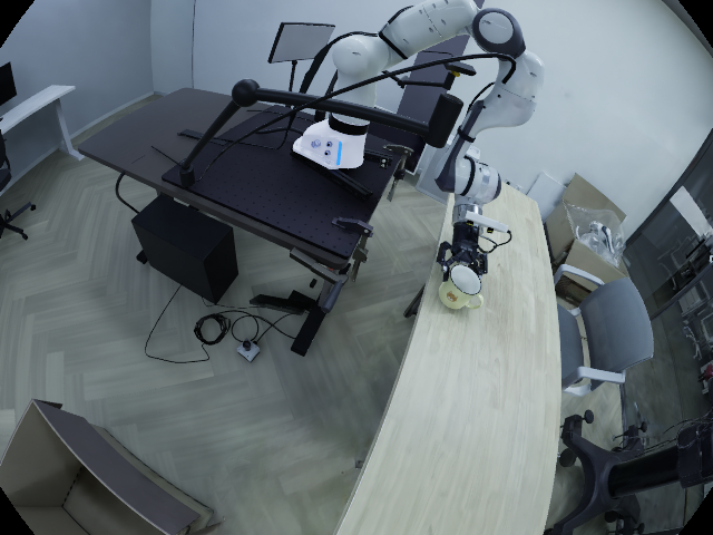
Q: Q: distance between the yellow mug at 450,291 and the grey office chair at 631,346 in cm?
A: 96.0 cm
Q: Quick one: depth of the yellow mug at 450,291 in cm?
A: 70.6 cm
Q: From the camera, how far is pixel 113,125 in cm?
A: 80.9 cm
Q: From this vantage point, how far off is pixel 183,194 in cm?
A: 66.4 cm
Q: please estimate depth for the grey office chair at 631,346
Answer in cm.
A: 78.8 cm
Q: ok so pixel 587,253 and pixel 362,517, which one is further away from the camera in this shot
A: pixel 587,253
